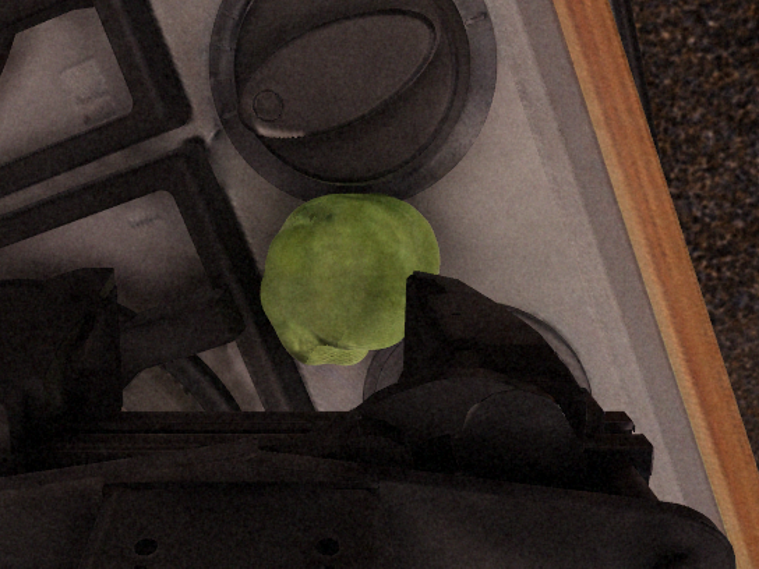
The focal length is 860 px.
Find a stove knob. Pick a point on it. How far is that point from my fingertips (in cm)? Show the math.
Where the fingertips would meet: at (262, 337), depth ≈ 15.0 cm
Stove knob: at (324, 92), depth ≈ 15.7 cm
Forward = object depth - fingertip depth = 15.7 - 15.0 = 0.7 cm
Right of the fingertips ≈ 1.1 cm
Down from the fingertips ≈ -4.4 cm
Total distance = √(forward² + right² + down²) = √(0.7² + 1.1² + (-4.4)²) = 4.6 cm
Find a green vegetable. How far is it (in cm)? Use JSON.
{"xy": [332, 254], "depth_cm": 15.5}
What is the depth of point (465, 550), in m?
0.09
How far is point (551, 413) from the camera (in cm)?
9.3
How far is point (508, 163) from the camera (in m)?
0.18
